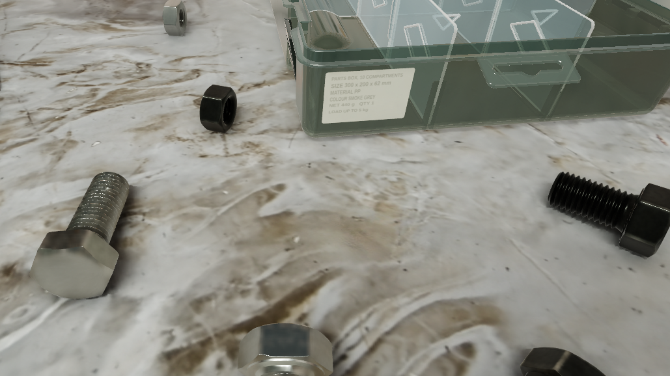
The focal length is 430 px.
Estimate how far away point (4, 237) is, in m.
0.170
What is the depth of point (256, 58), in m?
0.287
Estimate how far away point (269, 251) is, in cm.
16.6
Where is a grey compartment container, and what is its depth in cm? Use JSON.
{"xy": [545, 30], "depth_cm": 22.1}
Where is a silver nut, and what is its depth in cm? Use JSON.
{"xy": [174, 19], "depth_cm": 30.0}
